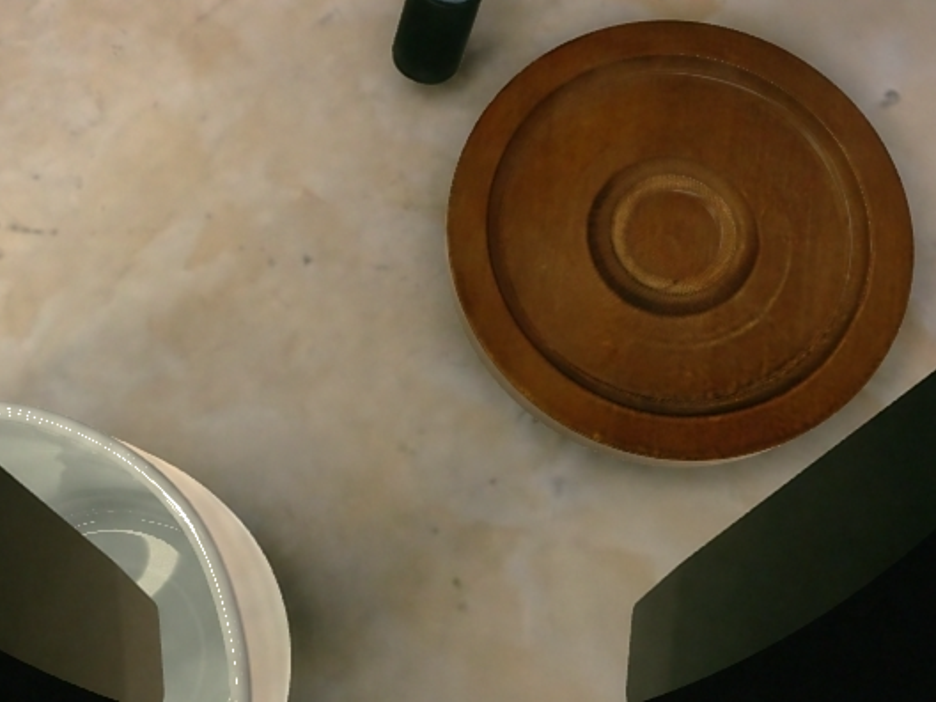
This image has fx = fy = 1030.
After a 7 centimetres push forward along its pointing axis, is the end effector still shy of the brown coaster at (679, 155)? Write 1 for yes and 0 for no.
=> 1
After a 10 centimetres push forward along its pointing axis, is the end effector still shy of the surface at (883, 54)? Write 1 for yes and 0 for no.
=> 1
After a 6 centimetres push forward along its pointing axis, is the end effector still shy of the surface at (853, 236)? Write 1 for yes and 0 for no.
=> 1
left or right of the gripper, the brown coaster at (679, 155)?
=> Right
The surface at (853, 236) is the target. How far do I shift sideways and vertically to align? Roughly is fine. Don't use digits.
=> Right eleven centimetres, up two centimetres
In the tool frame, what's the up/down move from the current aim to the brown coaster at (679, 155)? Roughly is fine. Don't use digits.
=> Up three centimetres
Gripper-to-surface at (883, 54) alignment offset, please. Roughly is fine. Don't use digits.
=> Right thirteen centimetres, up six centimetres
